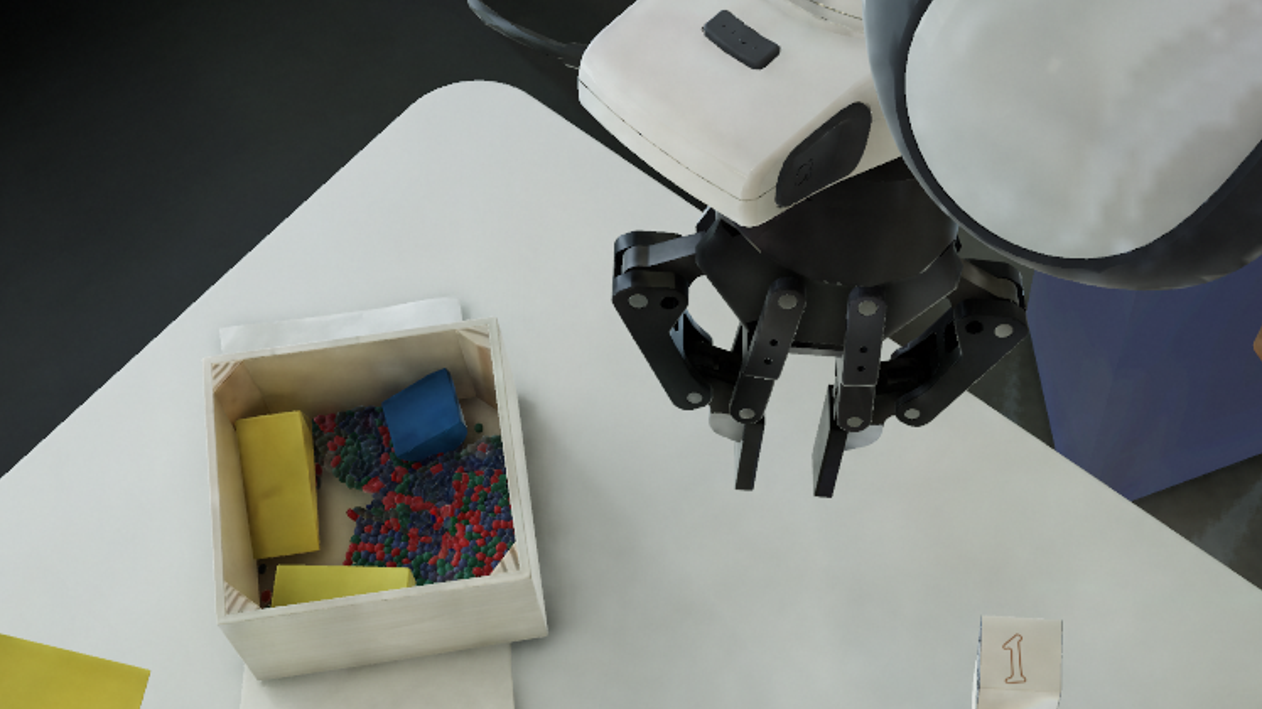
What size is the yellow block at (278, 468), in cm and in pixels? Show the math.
Real size ≈ 6.5 cm
Edge pixels: (272, 413), (290, 555)
Size in pixels = √((290 − 272)² + (555 − 413)²) = 143 px
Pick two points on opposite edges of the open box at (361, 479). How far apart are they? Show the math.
Real size ≈ 14.5 cm
Edge pixels: (342, 337), (387, 661)
Size in pixels = √((387 − 342)² + (661 − 337)²) = 327 px
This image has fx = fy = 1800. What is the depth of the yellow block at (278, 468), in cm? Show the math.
Depth = focal length × real size ÷ size in pixels = 1800 × 6.5 ÷ 143 = 81.8 cm
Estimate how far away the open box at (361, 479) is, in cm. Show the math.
Depth = focal length × real size ÷ size in pixels = 1800 × 14.5 ÷ 327 = 79.8 cm
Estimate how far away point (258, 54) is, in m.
1.267
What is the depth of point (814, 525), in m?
0.829
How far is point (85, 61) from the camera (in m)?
1.269
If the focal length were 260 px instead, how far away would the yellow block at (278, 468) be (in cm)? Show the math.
Depth = focal length × real size ÷ size in pixels = 260 × 6.5 ÷ 143 = 11.8 cm
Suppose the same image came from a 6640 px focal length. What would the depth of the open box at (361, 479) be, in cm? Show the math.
Depth = focal length × real size ÷ size in pixels = 6640 × 14.5 ÷ 327 = 294.4 cm
